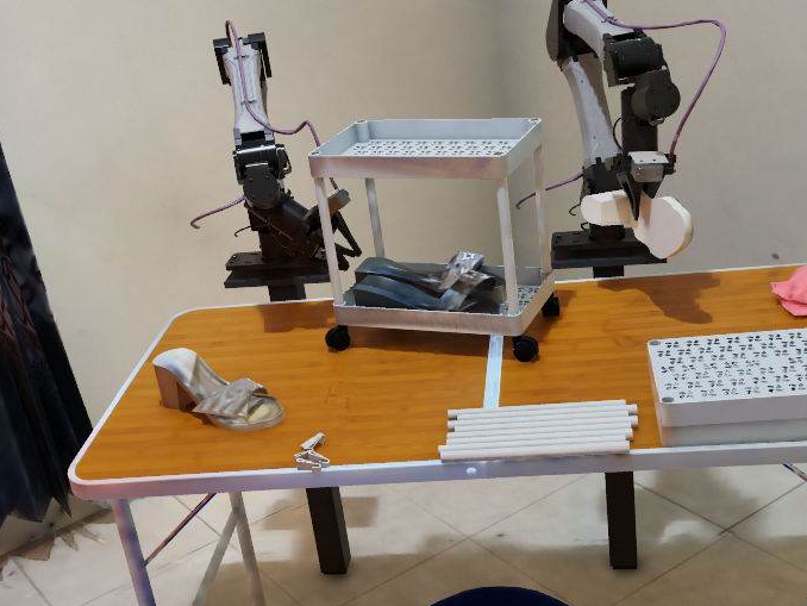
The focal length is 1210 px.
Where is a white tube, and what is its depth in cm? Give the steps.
Pixel: (477, 422)
Opposite edges: (447, 426), (627, 410)
Span in pixels = sqrt((627 - 447)**2 + (426 - 410)**2) = 181 px
Actual span ~ 24.9 cm
Distance from the camera = focal length * actual span / span in pixels = 1210 * 24.9 / 181 = 166.5 cm
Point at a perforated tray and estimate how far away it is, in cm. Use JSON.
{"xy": [439, 131], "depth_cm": 196.1}
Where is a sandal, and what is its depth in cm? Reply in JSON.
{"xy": [668, 236], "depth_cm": 185.4}
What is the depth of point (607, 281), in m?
2.113
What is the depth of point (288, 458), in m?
1.691
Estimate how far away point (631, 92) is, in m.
1.901
